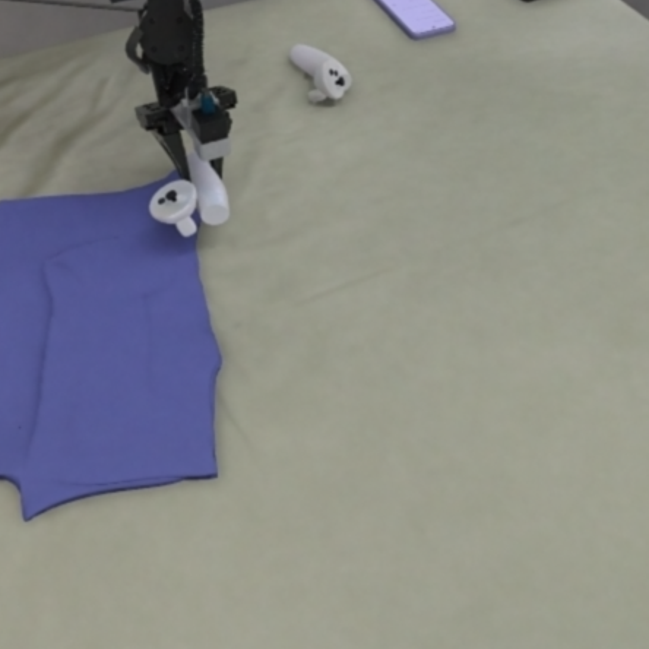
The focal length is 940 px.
[request] Could you check if the white vr controller seen at (209, 193) is closer to the camera than 40 cm?
[reply] nope
[request] Could you check if point (154, 105) is closer to the camera than 54 cm?
[reply] nope
[request] Could you check if point (180, 440) is closer to the camera than 40 cm?
[reply] nope
